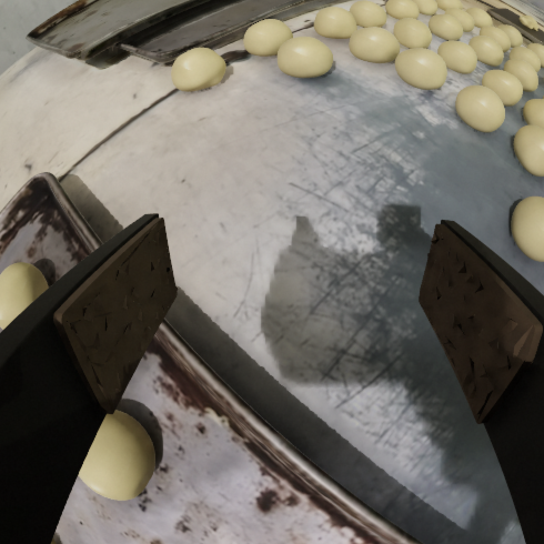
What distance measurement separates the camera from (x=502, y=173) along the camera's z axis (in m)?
0.232

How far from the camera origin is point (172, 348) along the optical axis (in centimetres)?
16.3

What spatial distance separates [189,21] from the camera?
1.228ft

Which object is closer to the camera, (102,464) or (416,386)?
(102,464)

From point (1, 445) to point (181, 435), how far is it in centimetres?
15.7

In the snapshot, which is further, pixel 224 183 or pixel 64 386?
pixel 224 183

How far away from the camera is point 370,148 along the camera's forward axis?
247 millimetres

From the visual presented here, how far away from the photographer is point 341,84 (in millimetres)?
284

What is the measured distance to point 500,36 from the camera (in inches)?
12.16

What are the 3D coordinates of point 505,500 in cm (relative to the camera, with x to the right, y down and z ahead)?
(16.5, 16.0, 13.1)

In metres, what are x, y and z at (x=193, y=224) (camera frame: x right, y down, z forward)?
(-0.059, -0.036, 0.228)

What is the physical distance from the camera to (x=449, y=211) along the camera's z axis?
0.717ft

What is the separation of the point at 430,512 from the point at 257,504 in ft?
0.371

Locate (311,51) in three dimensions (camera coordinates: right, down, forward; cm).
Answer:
(3.8, -22.7, 26.2)

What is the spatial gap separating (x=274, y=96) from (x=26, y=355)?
0.315 meters

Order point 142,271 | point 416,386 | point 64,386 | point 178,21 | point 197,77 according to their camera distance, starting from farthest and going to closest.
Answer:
1. point 178,21
2. point 197,77
3. point 416,386
4. point 142,271
5. point 64,386

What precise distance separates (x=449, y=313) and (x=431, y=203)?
192 millimetres

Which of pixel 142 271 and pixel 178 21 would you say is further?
pixel 178 21

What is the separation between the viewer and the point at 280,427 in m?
0.170

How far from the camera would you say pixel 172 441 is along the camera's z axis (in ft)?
0.525

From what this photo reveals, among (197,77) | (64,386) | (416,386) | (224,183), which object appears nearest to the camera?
(64,386)

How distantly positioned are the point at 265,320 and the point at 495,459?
19.1cm

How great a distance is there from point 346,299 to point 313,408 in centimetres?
7.3
